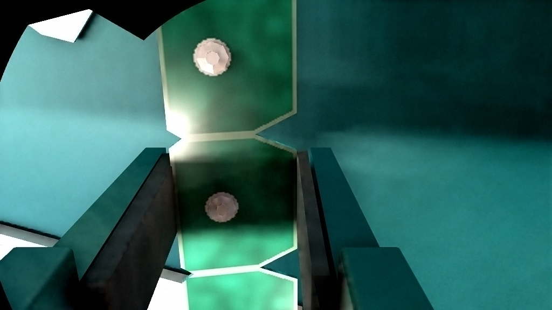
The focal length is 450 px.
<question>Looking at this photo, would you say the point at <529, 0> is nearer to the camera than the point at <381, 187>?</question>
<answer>Yes.</answer>
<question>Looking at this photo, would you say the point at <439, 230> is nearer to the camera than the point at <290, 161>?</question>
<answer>No.</answer>
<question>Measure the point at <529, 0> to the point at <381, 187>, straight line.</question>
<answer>62mm.</answer>
